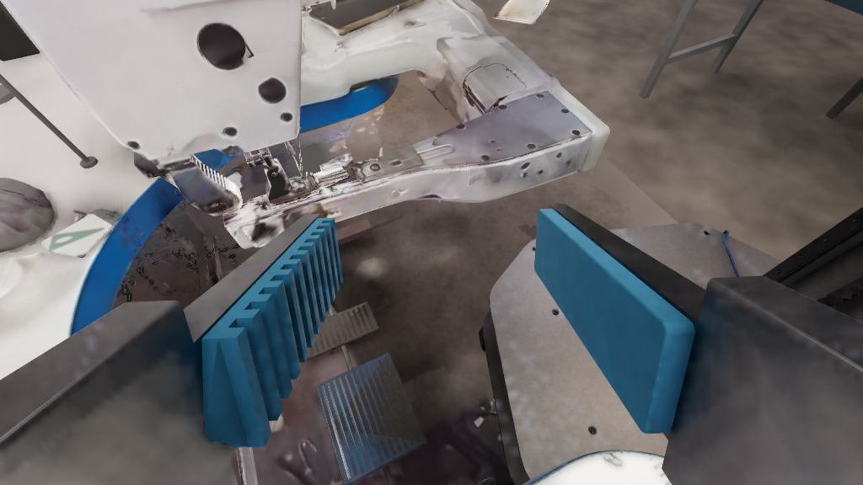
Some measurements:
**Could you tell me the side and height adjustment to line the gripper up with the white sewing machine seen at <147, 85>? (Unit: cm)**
14.7 centimeters left, 4.1 centimeters up

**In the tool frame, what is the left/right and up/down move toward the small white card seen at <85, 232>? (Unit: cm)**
32.5 centimeters left, 8.2 centimeters down

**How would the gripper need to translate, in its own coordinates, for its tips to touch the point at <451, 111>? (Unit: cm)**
3.2 centimeters right, 2.4 centimeters up, 44.0 centimeters forward

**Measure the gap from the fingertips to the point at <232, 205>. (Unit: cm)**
approx. 25.5 centimeters

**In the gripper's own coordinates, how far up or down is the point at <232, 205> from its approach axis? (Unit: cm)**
4.2 centimeters down

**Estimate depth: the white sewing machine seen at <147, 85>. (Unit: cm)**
approx. 19.2 centimeters

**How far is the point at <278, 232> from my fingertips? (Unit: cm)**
approx. 26.9 centimeters

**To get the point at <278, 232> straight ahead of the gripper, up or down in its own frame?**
down

